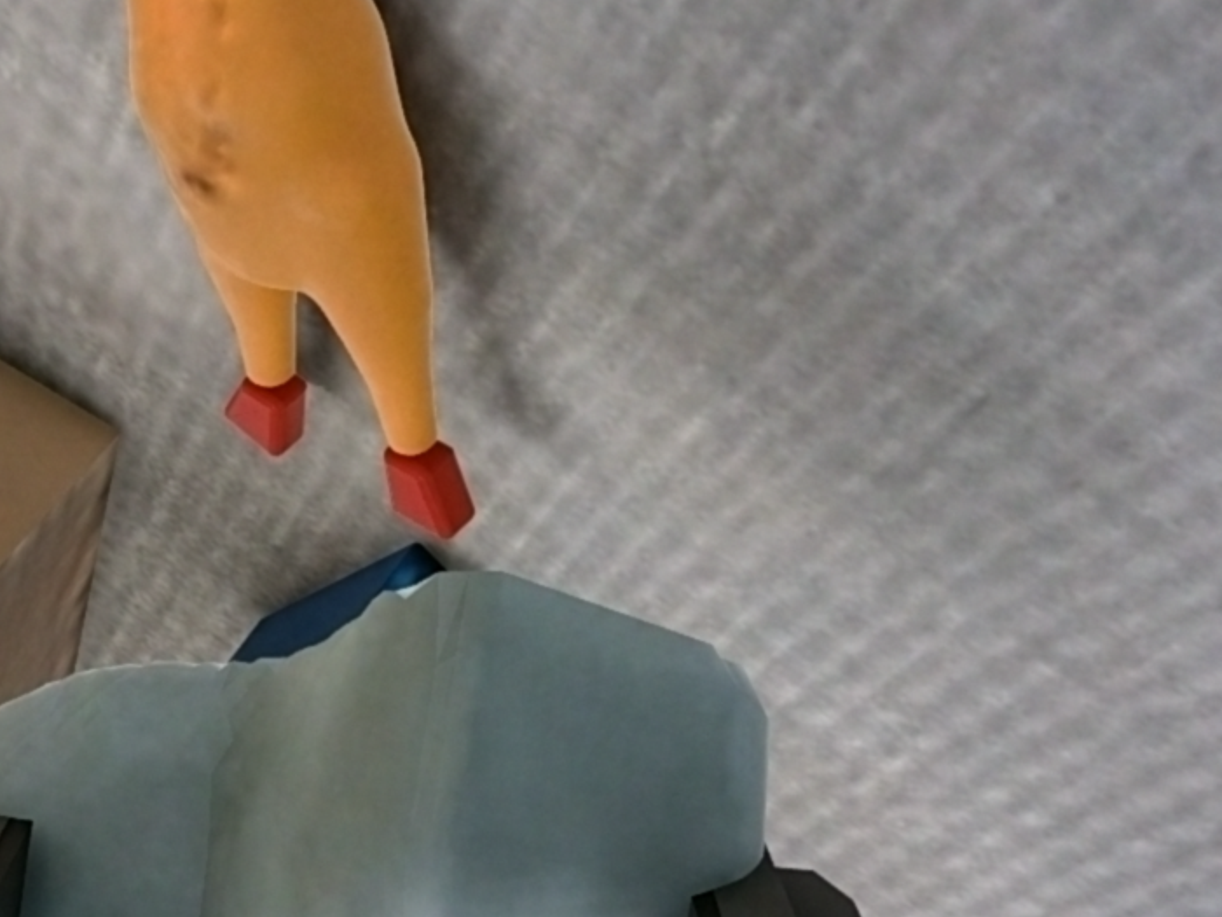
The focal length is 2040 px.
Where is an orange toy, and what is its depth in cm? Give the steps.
Pixel: (332, 210)
Opposite edges: (174, 196), (409, 132)
Size in the image = √((409 - 174)² + (196 - 132)²) = 244 px
Actual size ≈ 3.7 cm
Depth = focal length · actual size / size in the image = 2040 · 3.7 / 244 = 30.9 cm
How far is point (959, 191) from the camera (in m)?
0.285
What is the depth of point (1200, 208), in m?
0.268
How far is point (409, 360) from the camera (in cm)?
32.9
